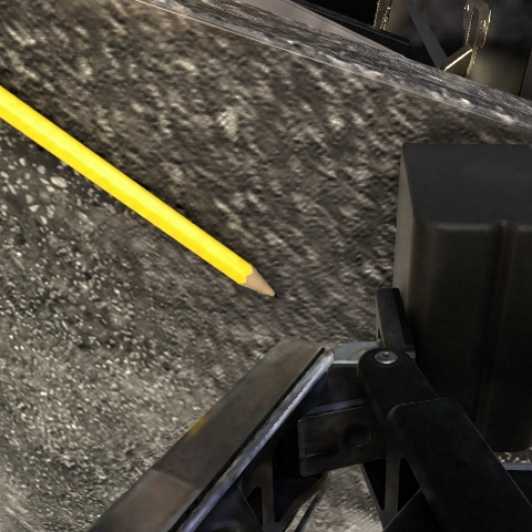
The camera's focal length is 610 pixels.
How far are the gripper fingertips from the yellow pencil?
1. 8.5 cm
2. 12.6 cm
1

